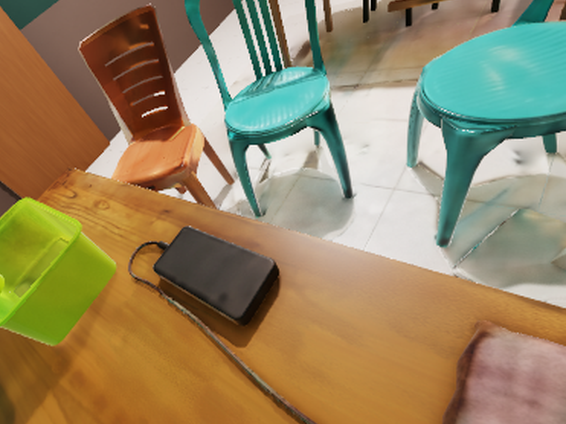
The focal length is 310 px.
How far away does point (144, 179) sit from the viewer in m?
1.116

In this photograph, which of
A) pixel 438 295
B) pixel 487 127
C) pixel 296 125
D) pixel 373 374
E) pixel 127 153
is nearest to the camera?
pixel 373 374

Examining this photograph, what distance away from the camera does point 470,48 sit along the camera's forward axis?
1.072 meters

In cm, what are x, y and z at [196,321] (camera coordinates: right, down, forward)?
(-10.4, 12.3, 32.1)

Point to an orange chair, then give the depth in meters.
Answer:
(156, 159), 1.182 meters

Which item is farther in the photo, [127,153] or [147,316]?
[127,153]

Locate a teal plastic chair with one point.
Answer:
(289,104)

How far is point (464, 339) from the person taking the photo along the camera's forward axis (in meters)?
0.279

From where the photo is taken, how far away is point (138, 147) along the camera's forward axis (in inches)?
50.53

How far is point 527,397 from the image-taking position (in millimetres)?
234

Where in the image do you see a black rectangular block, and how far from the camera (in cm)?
[214,266], 34.4 cm

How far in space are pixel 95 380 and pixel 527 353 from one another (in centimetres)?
38.9

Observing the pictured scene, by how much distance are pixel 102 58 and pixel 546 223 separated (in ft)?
5.293

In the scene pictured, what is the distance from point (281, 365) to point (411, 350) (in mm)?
106

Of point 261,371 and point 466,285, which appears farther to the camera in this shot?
point 466,285

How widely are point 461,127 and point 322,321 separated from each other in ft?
2.494

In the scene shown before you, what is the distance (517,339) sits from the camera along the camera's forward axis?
0.257 meters

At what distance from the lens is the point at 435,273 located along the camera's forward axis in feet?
1.042

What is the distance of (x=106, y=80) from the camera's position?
1176mm

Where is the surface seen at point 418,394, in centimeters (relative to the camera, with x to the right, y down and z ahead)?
(9.2, 13.9, 25.7)
